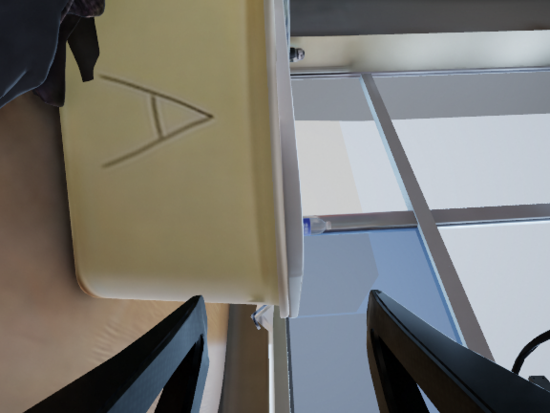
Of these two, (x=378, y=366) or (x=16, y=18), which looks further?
(x=16, y=18)

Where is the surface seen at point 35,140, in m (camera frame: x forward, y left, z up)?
(0.186, 0.147, 0.041)

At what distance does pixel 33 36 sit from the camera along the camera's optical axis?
119mm

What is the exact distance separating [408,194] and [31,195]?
130.2 cm

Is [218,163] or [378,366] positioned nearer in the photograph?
[378,366]

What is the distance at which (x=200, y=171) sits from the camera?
19.3 cm

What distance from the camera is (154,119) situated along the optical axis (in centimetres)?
19.4

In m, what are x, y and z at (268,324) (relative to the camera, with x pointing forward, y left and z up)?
(0.246, 0.005, -0.102)

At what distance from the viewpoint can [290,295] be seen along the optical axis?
0.587 ft

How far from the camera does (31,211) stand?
0.18m

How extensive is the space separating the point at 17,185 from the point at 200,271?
114mm

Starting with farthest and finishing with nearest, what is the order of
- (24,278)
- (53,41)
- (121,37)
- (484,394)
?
1. (121,37)
2. (24,278)
3. (53,41)
4. (484,394)

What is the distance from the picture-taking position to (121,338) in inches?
10.36

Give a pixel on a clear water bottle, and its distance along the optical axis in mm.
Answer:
[318,225], 994 mm

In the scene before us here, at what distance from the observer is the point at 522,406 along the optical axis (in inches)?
1.61

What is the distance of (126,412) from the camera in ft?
0.17

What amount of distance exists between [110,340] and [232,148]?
0.639ft
